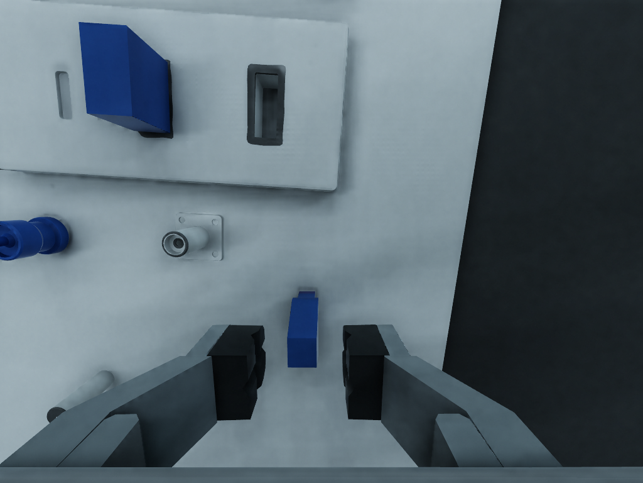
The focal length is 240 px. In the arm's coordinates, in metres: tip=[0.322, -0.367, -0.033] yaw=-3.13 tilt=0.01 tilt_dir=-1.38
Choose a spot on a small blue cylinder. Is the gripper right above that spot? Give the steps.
Small blue cylinder: at (35, 236)
Going straight down, the gripper lands at: (308, 312)
Offset right in the picture ≈ -0.093 m
Offset up in the picture ≈ 0.033 m
Picture right, in the arm's axes = (cos(yaw), sin(yaw)) = (cos(-3.13), sin(-3.13)) = (-1.000, -0.012)
Picture up, in the arm's axes = (-sin(yaw), cos(yaw)) = (0.012, -1.000)
Move = offset right × picture right + offset up × picture up = -0.093 × (-1.000, -0.012) + 0.033 × (0.012, -1.000) = (0.093, -0.032) m
Target = tip + move = (0.322, -0.367) + (0.093, -0.032) = (0.415, -0.399) m
Distance to move = √(0.093² + (-0.032)²) = 0.098 m
Lined up (within 0.02 m)? 0.098 ≥ 0.02, so no
